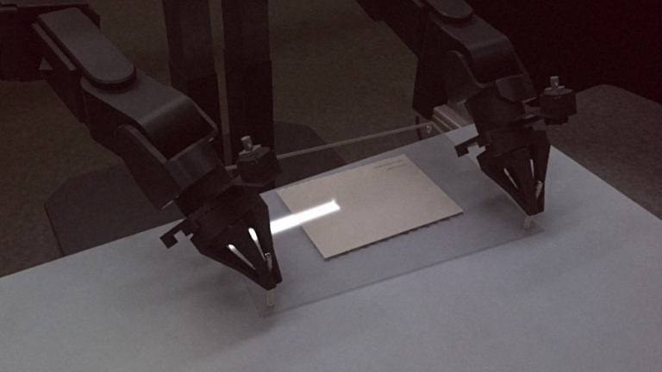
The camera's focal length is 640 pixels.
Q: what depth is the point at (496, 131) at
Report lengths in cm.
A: 67.7 centimetres
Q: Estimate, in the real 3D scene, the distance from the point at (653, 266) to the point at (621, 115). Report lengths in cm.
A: 156.7 centimetres
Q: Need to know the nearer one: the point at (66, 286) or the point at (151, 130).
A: the point at (151, 130)
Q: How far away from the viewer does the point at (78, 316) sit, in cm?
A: 61.5 centimetres
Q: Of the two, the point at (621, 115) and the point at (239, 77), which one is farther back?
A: the point at (621, 115)
